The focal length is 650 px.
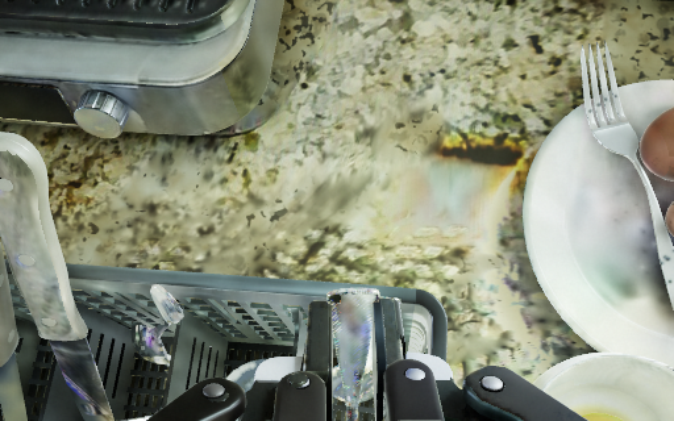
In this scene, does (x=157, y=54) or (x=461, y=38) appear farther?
(x=461, y=38)

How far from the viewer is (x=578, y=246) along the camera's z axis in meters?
0.391

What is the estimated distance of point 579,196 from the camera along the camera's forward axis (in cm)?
40.2

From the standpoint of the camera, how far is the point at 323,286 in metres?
0.254

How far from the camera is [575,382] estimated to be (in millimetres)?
356

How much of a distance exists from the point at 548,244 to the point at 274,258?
167mm

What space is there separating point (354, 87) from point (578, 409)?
24.6 cm

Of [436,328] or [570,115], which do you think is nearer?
[436,328]

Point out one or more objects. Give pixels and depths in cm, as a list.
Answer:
- silver utensil [140,338]: 35.0 cm
- knife [32,228]: 23.1 cm
- fork [614,132]: 39.7 cm

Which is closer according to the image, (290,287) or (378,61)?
(290,287)

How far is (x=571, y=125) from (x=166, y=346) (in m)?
0.285

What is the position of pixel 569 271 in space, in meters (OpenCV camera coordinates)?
(0.137, 0.036, 0.382)

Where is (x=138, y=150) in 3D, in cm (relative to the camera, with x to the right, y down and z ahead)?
(-13.6, -4.1, 44.4)

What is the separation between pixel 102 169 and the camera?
442mm

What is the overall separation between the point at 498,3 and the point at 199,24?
218 millimetres

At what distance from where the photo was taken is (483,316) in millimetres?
387

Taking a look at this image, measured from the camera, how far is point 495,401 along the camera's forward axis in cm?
14.4

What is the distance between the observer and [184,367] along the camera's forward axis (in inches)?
12.38
